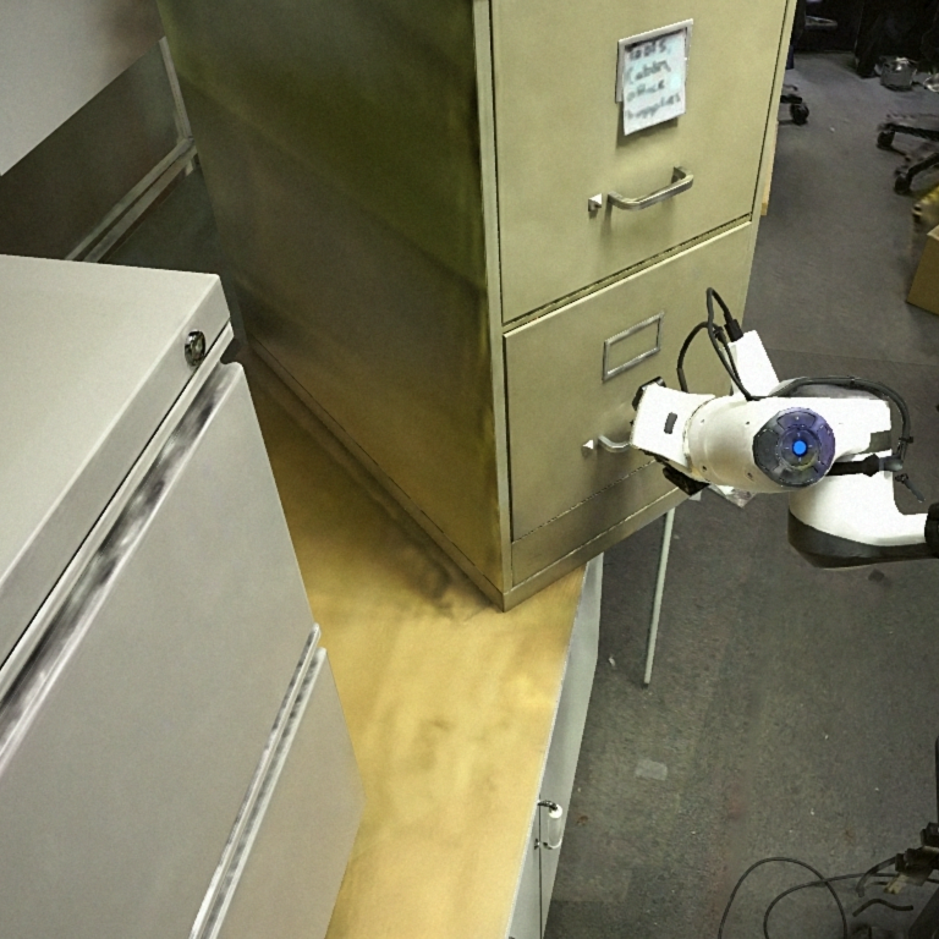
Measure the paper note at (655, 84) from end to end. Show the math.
True size ~ 7.7 cm
Endpoints: (655, 36), (655, 124)
Apparent size = 124 - 36 = 88 px
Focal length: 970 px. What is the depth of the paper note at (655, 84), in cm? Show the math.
Depth = focal length * true size / apparent size = 970 * 7.7 / 88 = 84.9 cm
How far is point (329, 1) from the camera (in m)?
0.880
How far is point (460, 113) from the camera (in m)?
0.791
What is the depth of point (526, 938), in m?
1.414
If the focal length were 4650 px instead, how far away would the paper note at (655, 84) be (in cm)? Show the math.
Depth = focal length * true size / apparent size = 4650 * 7.7 / 88 = 406.9 cm
